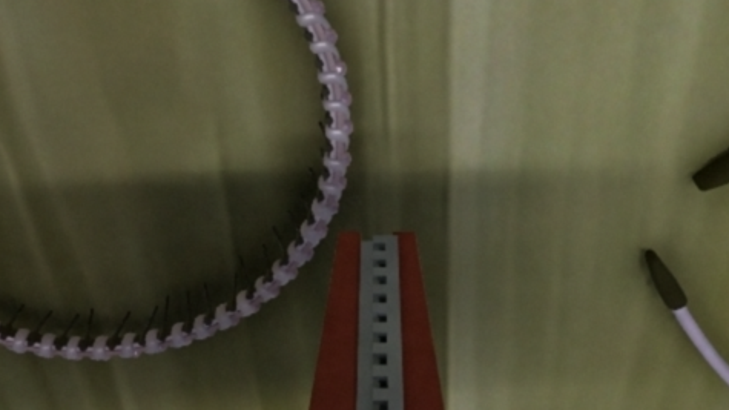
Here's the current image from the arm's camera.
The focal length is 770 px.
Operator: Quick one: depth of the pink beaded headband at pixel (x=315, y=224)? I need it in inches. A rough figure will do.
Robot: 7
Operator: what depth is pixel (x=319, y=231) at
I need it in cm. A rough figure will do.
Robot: 19
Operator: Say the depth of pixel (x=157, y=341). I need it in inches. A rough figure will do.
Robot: 8
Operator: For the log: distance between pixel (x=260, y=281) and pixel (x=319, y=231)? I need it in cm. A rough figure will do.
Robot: 2
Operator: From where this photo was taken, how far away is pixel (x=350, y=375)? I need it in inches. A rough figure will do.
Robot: 4
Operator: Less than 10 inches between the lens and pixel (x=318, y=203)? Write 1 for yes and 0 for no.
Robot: 1
